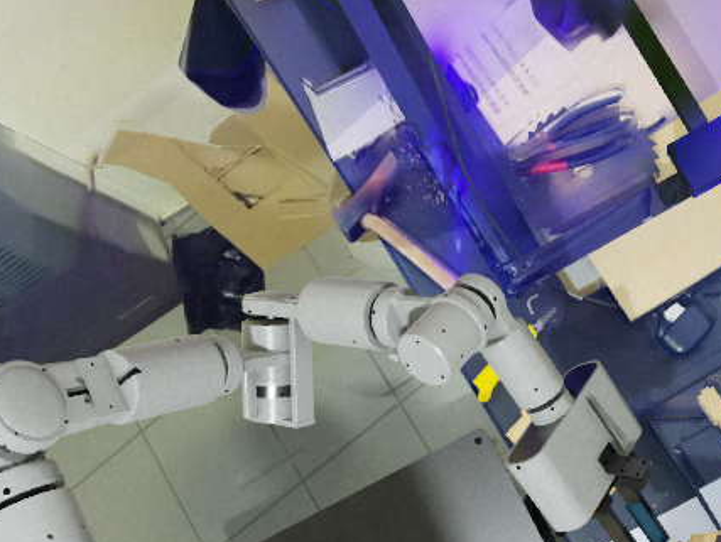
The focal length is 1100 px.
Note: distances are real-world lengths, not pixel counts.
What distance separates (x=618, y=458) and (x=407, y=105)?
52.4 centimetres

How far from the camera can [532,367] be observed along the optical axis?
1.056 m

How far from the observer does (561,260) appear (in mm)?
1294

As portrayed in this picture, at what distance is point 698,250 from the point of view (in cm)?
131.2

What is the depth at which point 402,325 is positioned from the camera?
1.087 meters

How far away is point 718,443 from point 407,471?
0.695 m

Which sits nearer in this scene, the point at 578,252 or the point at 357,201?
the point at 578,252

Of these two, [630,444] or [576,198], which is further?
[576,198]

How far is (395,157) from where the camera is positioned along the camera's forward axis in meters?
1.439

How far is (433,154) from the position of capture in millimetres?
1360

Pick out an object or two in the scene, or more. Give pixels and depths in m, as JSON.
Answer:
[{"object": "pliers", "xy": [536, 151], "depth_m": 1.366}, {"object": "small dark rounded case", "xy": [688, 328], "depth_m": 1.305}]

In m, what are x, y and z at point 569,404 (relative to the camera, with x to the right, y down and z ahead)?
(0.204, 0.130, 1.075)

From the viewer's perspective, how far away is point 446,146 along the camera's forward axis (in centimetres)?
135.7

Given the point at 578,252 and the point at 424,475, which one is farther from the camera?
the point at 424,475

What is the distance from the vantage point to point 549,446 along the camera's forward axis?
103.9 cm

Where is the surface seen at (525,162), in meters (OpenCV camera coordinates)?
(0.206, -0.134, 1.382)

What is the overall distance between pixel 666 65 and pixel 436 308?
1.457ft

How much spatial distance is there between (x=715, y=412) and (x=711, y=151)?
29.6cm
